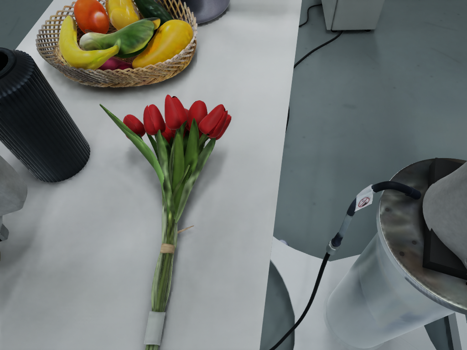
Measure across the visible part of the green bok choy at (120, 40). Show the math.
Physical span ≈ 5.0 cm
Endpoints: (119, 30), (124, 58)
Apparent span = √((124 - 119)² + (58 - 30)²) = 28 px
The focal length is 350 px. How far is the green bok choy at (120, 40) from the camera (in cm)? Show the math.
Distance from the camera = focal length · physical span / apparent span = 350 · 5.0 / 28 = 62.5 cm
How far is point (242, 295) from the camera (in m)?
0.46
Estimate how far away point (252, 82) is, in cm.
66.8
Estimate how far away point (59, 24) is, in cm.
72.2
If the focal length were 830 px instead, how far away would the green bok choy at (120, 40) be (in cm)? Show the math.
Distance from the camera = focal length · physical span / apparent span = 830 · 5.0 / 28 = 148.2 cm
